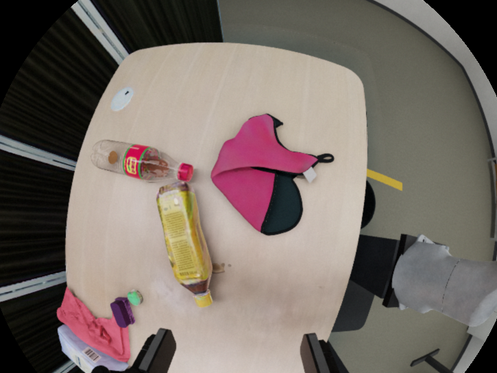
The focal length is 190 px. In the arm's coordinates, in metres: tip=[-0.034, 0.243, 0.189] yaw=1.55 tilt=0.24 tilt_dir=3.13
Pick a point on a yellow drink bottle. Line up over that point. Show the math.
Yellow drink bottle: pixel (188, 268)
Where the gripper would land: (245, 262)
Gap right in the picture ≈ -0.087 m
Gap up in the picture ≈ 0.001 m
Picture right, in the arm's axes = (cos(yaw), sin(yaw)) = (cos(1.55), sin(1.55)) = (0.021, 1.000)
Picture up, in the arm's axes = (-sin(yaw), cos(yaw)) = (-1.000, 0.021)
Move = gap right × picture right + gap up × picture up = -0.087 × (0.021, 1.000) + 0.001 × (-1.000, 0.021) = (-0.003, -0.087) m
New position = tip + move = (-0.034, 0.243) + (-0.003, -0.087) = (-0.037, 0.156) m
Distance to move = √((-0.003)² + (-0.087)²) = 0.087 m
Already lined up (within 0.02 m)? 0.087 ≥ 0.02, so no
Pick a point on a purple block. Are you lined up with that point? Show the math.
Purple block: pixel (118, 308)
Where the gripper would land: (245, 262)
Gap right in the picture ≈ -0.266 m
Gap up in the picture ≈ -0.118 m
Picture right, in the arm's axes = (cos(yaw), sin(yaw)) = (cos(1.55), sin(1.55)) = (0.021, 1.000)
Picture up, in the arm's axes = (-sin(yaw), cos(yaw)) = (-1.000, 0.021)
Move = gap right × picture right + gap up × picture up = -0.266 × (0.021, 1.000) + (-0.118) × (-1.000, 0.021) = (0.112, -0.268) m
New position = tip + move = (-0.034, 0.243) + (0.112, -0.268) = (0.078, -0.025) m
Distance to move = √(0.112² + (-0.268)²) = 0.290 m
Lined up (within 0.02 m)? 0.290 ≥ 0.02, so no
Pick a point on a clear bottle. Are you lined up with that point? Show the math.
Clear bottle: pixel (147, 164)
Where the gripper would land: (245, 262)
Gap right in the picture ≈ -0.161 m
Gap up in the picture ≈ 0.166 m
Picture right, in the arm's axes = (cos(yaw), sin(yaw)) = (cos(1.55), sin(1.55)) = (0.021, 1.000)
Picture up, in the arm's axes = (-sin(yaw), cos(yaw)) = (-1.000, 0.021)
Move = gap right × picture right + gap up × picture up = -0.161 × (0.021, 1.000) + 0.166 × (-1.000, 0.021) = (-0.169, -0.158) m
New position = tip + move = (-0.034, 0.243) + (-0.169, -0.158) = (-0.203, 0.085) m
Distance to move = √((-0.169)² + (-0.158)²) = 0.231 m
Lined up (within 0.02 m)? 0.231 ≥ 0.02, so no
